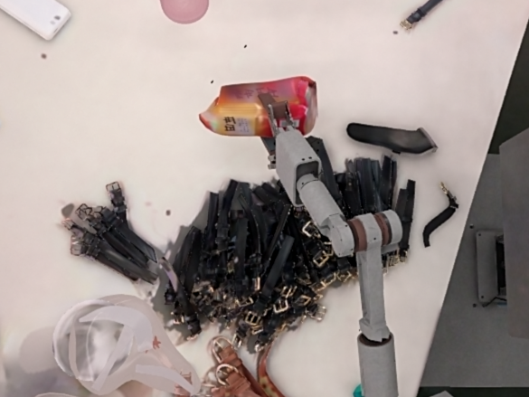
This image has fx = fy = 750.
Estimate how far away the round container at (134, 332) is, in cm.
125.9
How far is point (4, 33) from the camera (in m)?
1.462
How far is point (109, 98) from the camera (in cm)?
145.6
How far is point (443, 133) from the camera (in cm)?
152.0
